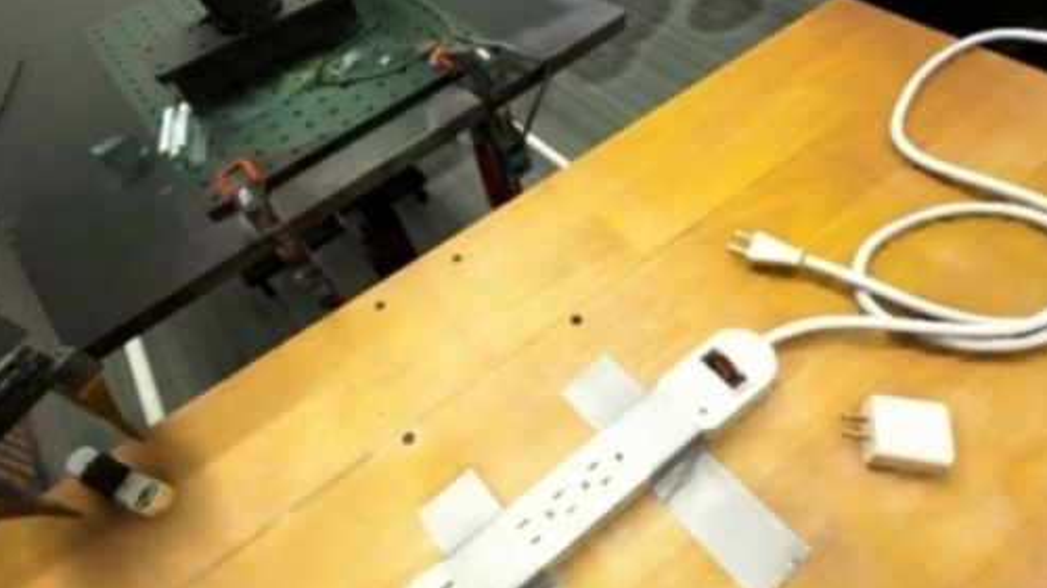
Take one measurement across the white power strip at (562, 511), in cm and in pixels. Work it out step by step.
True size ≈ 8.5 cm
Edge pixels: (525, 543), (630, 453)
Size in pixels = √((630 - 525)² + (543 - 453)²) = 138 px
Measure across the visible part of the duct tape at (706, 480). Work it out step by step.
True size ≈ 18.8 cm
Edge pixels: (590, 366), (786, 577)
Size in pixels = √((786 - 590)² + (577 - 366)²) = 288 px
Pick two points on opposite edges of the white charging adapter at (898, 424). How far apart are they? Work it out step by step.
True size ≈ 4.2 cm
Edge pixels: (893, 466), (902, 400)
Size in pixels = √((902 - 893)² + (466 - 400)²) = 67 px
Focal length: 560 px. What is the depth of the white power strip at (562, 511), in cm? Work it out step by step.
Distance from the camera = focal length × true size / size in pixels = 560 × 8.5 / 138 = 34.5 cm
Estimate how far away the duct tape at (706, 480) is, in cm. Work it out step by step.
Distance from the camera = focal length × true size / size in pixels = 560 × 18.8 / 288 = 36.6 cm
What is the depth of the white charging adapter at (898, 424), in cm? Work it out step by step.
Distance from the camera = focal length × true size / size in pixels = 560 × 4.2 / 67 = 35.1 cm
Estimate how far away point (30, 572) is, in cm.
39.7
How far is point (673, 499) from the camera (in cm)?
36.7
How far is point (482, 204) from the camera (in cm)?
162.3
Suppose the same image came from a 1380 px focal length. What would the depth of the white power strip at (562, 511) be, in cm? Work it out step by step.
Distance from the camera = focal length × true size / size in pixels = 1380 × 8.5 / 138 = 85.0 cm
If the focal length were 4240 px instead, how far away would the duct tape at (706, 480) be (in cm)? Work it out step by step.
Distance from the camera = focal length × true size / size in pixels = 4240 × 18.8 / 288 = 276.8 cm
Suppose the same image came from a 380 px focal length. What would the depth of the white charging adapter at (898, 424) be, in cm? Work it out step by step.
Distance from the camera = focal length × true size / size in pixels = 380 × 4.2 / 67 = 23.8 cm
